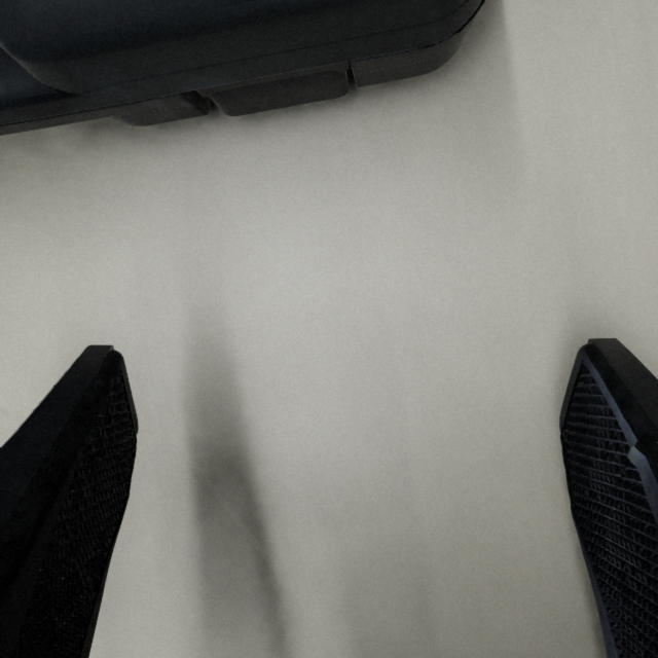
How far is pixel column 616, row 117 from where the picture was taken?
15.7 centimetres
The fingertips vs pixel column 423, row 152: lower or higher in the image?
lower
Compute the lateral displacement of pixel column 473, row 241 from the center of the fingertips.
right: 2.8 centimetres
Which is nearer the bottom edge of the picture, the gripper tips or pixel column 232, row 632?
pixel column 232, row 632
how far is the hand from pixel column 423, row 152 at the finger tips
6.2 centimetres
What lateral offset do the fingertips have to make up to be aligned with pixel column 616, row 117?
right: 5.8 centimetres
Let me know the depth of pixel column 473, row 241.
16.1 centimetres
